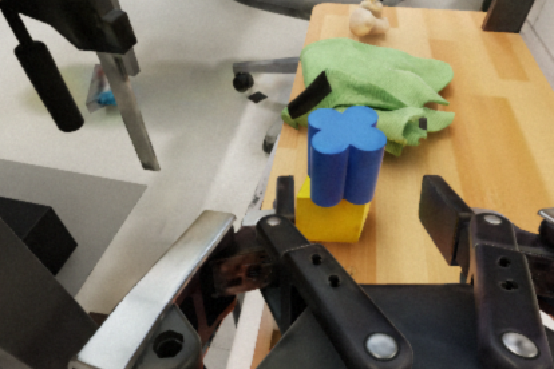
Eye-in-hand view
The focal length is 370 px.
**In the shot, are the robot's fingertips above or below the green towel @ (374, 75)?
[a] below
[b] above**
a

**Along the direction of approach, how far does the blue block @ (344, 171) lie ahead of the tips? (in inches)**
0.8 inches

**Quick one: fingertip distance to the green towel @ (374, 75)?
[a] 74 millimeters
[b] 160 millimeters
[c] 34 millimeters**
b

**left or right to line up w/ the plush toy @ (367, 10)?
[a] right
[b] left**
a

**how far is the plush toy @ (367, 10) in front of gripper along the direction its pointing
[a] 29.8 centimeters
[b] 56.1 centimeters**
a

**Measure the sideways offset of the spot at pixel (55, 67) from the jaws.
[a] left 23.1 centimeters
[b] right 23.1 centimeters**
a

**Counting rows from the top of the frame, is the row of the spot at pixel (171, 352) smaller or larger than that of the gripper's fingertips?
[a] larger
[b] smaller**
a

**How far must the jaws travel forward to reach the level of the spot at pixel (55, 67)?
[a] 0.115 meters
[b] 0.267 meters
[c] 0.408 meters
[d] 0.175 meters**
d

